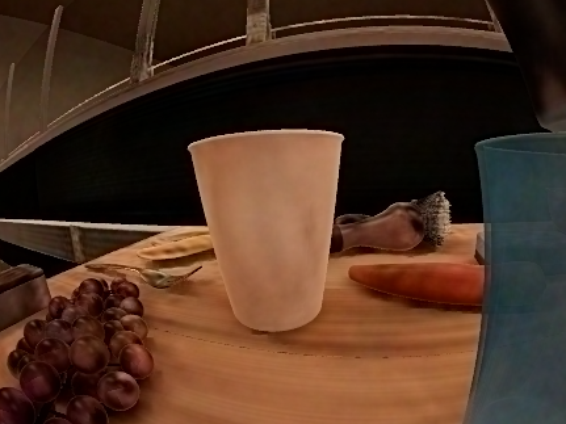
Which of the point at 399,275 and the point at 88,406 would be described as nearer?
the point at 88,406

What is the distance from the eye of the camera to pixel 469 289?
0.449 feet

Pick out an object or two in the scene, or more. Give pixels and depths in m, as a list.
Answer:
- dark purple grapes [36, 369]: 0.059 m
- dark rectangular block [9, 296]: 0.125 m
- steel table fork [167, 281]: 0.220 m
- yellow bananas [175, 248]: 0.270 m
- orange-red vegetable [426, 276]: 0.155 m
- white cup [265, 209]: 0.124 m

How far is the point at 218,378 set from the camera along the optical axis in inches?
4.27

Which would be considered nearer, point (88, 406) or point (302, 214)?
point (88, 406)

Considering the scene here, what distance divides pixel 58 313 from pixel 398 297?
0.732 ft

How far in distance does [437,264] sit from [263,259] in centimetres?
11.6

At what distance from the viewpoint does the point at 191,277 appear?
0.237 metres

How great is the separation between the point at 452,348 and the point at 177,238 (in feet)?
1.061

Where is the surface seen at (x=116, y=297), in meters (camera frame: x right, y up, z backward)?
(-0.116, -0.059, -0.156)

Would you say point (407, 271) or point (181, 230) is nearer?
point (407, 271)

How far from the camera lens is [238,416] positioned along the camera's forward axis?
0.280ft

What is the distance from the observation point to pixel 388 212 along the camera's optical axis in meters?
0.271

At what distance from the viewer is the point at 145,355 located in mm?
103

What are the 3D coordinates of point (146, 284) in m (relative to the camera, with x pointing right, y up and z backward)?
(-0.126, -0.066, -0.221)

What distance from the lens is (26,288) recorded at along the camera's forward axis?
0.467ft

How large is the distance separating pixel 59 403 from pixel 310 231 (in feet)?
0.512

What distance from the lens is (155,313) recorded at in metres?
0.170
